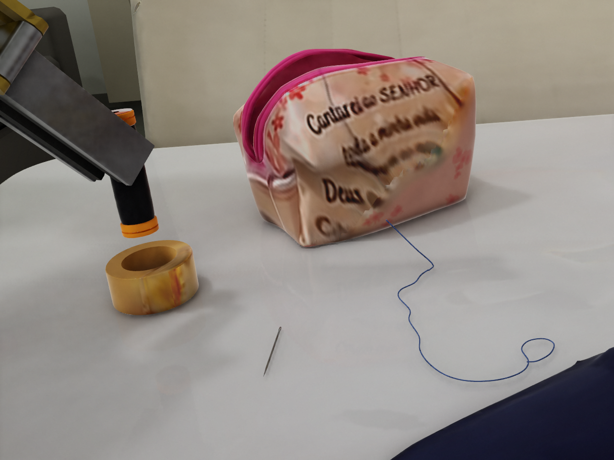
The yellowish roll less wide than 2.4 cm?
no
Confirm or deny: the pink pouch located at (339, 107) is wider than 30 cm.
no
